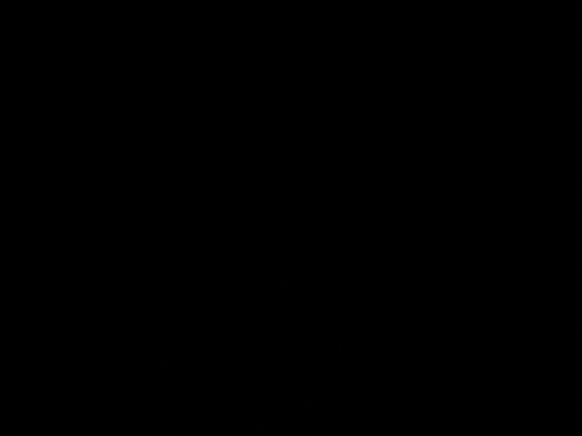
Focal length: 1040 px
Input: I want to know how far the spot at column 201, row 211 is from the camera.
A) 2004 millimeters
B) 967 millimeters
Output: B
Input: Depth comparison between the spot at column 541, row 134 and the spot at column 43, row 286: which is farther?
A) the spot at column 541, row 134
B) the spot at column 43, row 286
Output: B
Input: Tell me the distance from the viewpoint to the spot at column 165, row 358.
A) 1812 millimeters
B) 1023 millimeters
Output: B
